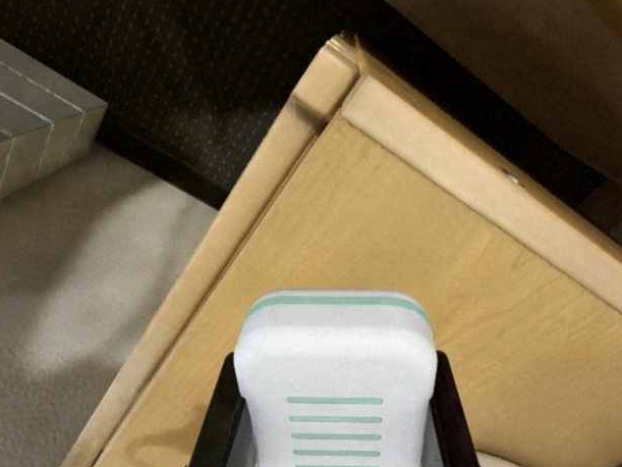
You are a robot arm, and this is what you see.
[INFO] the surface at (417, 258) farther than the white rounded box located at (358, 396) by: 90 millimetres
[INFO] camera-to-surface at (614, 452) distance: 225 millimetres
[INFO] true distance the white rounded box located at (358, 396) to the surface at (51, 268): 616 millimetres
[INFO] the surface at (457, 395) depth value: 79 millimetres
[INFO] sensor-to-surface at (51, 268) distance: 570 millimetres
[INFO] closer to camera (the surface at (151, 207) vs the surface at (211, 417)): the surface at (211, 417)
